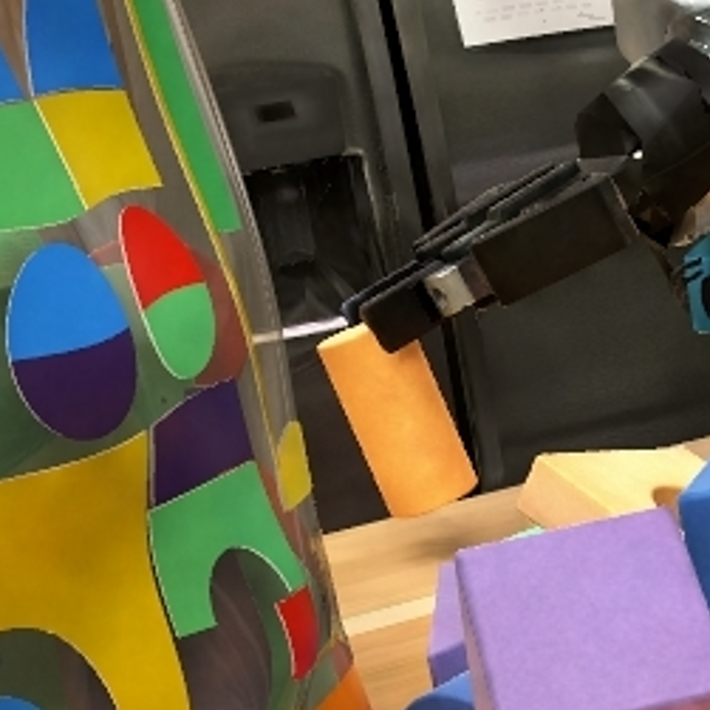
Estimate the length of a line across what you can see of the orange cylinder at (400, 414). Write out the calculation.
Real size ≈ 3.6 cm
Opposite edges: (356, 434), (441, 397)
Size in pixels = √((441 - 356)² + (434 - 397)²) = 93 px
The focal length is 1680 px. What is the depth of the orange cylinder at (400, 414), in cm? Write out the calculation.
Depth = focal length × real size / size in pixels = 1680 × 3.6 / 93 = 65.0 cm
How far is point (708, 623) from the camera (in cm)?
26.4
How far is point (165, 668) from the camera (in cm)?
29.5
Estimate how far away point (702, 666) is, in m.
0.260
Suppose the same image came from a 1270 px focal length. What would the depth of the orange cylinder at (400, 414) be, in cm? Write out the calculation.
Depth = focal length × real size / size in pixels = 1270 × 3.6 / 93 = 49.2 cm
